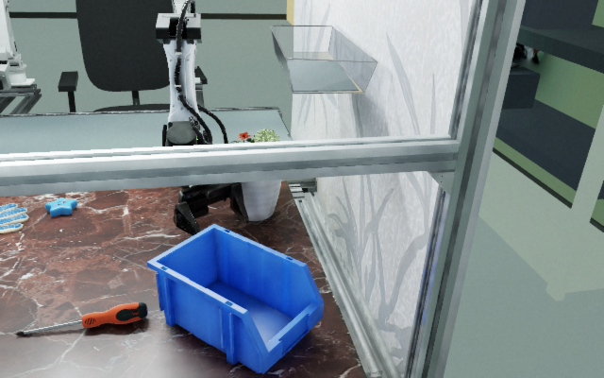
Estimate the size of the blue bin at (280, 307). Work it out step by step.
Real size ≈ 25.9 cm
Opposite edges: (166, 250), (304, 336)
Size in the image = √((304 - 166)² + (336 - 250)²) = 163 px
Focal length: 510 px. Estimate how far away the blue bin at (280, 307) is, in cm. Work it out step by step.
Depth = focal length · real size / size in the image = 510 · 25.9 / 163 = 81.0 cm
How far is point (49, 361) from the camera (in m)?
0.76
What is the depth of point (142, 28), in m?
2.59
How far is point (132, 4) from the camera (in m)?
2.54
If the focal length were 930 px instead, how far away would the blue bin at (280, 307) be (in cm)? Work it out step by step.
Depth = focal length · real size / size in the image = 930 · 25.9 / 163 = 147.8 cm
